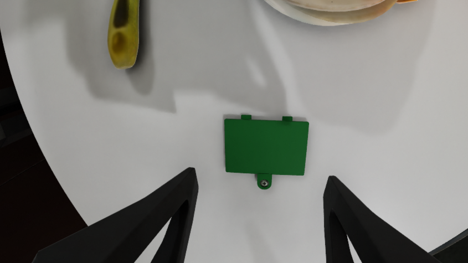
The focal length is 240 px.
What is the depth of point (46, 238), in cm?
71.2
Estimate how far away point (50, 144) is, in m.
0.150
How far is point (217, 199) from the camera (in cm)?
15.0
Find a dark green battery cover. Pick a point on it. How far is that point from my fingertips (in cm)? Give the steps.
Where the fingertips would meet: at (261, 182), depth ≈ 10.6 cm
Dark green battery cover: at (280, 141), depth ≈ 13.2 cm
Ahead = object depth − fingertip depth = 13.2 − 10.6 = 2.6 cm
Right of the fingertips ≈ 1.1 cm
Down from the fingertips ≈ -1.8 cm
Straight-line distance = √(ahead² + right² + down²) = √(2.6² + 1.1² + (-1.8)²) = 3.3 cm
